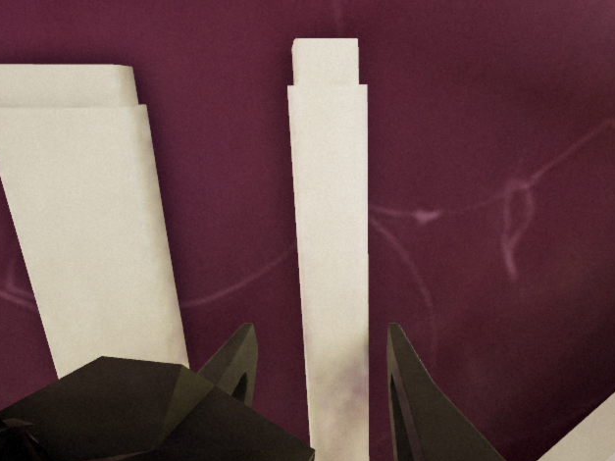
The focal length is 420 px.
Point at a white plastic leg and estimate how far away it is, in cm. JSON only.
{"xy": [337, 422], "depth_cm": 14.3}
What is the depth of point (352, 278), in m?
0.13
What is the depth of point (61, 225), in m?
0.12
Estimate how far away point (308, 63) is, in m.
0.11
